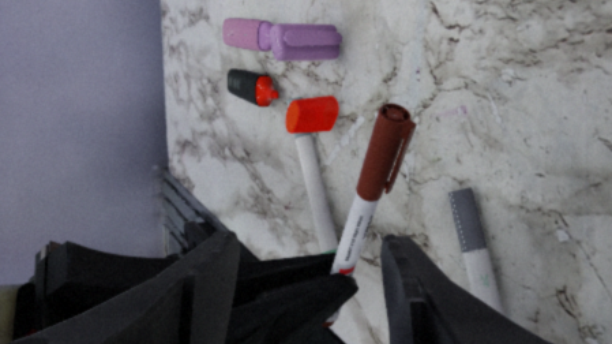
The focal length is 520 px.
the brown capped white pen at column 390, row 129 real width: 1.3 cm
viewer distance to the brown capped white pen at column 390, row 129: 17.7 cm
